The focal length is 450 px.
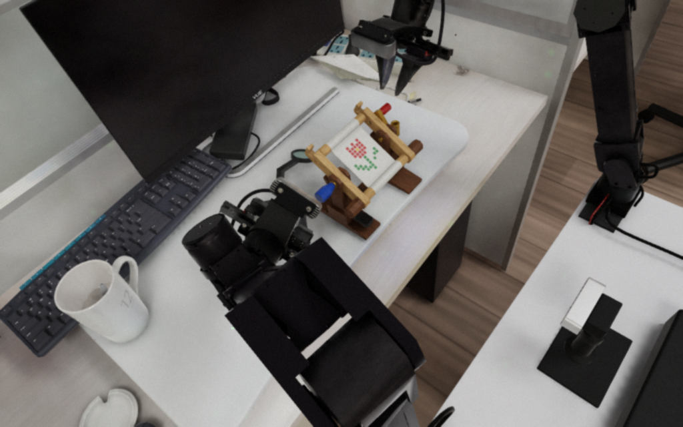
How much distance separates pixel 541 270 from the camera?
75.4cm

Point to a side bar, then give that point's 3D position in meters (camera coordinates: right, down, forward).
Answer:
(325, 167), at (-0.026, -0.073, 0.717)

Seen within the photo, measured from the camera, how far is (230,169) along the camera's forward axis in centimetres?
87.5

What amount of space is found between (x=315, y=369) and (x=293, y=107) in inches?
30.97

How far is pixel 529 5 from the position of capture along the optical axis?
36.06 inches

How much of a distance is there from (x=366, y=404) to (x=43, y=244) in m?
0.85

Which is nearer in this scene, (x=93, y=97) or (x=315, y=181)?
(x=93, y=97)

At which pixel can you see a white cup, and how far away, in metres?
(79,284), 0.667 metres

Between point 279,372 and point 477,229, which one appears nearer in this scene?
point 279,372

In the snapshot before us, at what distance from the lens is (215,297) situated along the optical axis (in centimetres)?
73.7

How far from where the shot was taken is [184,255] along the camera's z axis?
794mm

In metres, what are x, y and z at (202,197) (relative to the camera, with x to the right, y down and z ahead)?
(-0.257, -0.030, 0.839)

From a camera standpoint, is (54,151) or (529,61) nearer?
(54,151)

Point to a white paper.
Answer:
[349,68]

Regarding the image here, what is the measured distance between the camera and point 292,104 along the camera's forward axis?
3.308ft

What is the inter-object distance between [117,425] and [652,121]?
86.32 inches

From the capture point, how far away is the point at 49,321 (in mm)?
721

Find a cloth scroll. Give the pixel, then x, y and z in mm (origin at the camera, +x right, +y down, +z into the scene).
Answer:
(353, 148), at (19, -107, 747)

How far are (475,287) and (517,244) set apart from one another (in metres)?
0.24

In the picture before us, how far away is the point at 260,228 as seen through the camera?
0.64 meters

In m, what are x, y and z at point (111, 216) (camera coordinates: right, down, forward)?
(-0.425, 0.006, 0.840)
